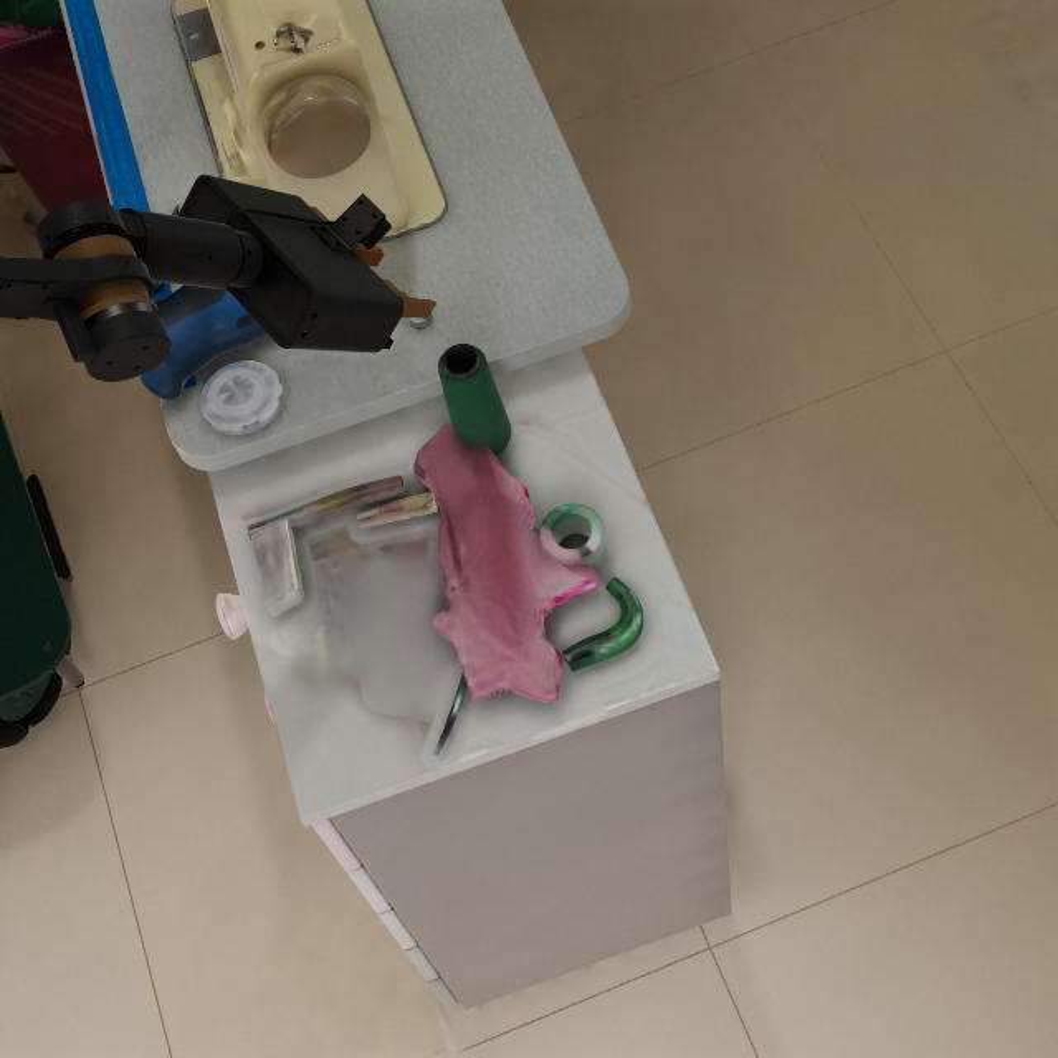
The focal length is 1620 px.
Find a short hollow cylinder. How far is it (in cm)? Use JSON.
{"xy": [569, 518], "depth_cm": 125.8}
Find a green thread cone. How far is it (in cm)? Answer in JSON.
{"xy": [470, 392], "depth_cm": 124.4}
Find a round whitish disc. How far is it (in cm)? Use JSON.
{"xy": [242, 384], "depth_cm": 132.9}
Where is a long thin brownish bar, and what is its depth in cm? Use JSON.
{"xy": [349, 496], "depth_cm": 130.8}
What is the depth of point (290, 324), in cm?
104.4
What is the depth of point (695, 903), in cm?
170.1
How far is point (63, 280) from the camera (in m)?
0.908
